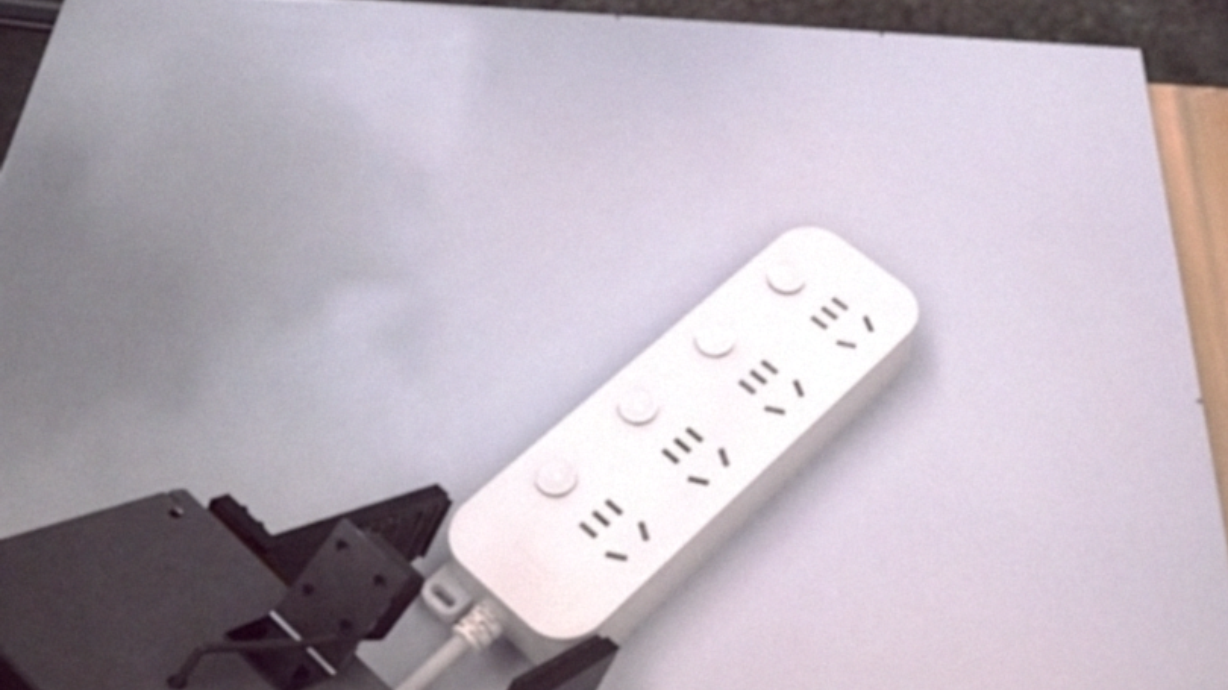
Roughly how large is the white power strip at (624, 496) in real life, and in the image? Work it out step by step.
Actual size ≈ 21.7 cm
Edge pixels: (465, 642), (878, 267)
Apparent size = sqrt((878 - 465)^2 + (642 - 267)^2) = 558 px
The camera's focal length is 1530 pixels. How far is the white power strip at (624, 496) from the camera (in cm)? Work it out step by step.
Depth = focal length * actual size / apparent size = 1530 * 21.7 / 558 = 59.5 cm
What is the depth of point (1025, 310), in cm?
64.6
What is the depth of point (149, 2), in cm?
70.4
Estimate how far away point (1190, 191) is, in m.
0.716
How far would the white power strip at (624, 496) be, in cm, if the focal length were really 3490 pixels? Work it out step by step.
Depth = focal length * actual size / apparent size = 3490 * 21.7 / 558 = 135.7 cm
